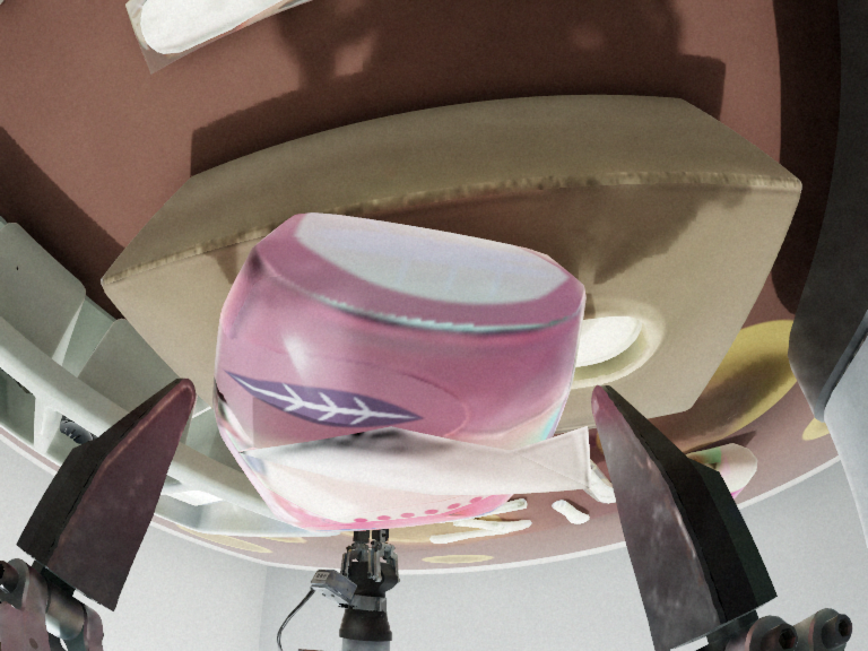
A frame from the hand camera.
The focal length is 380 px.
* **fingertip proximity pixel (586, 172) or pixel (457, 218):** Pixel (457, 218).
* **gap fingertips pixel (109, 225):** 21 cm.
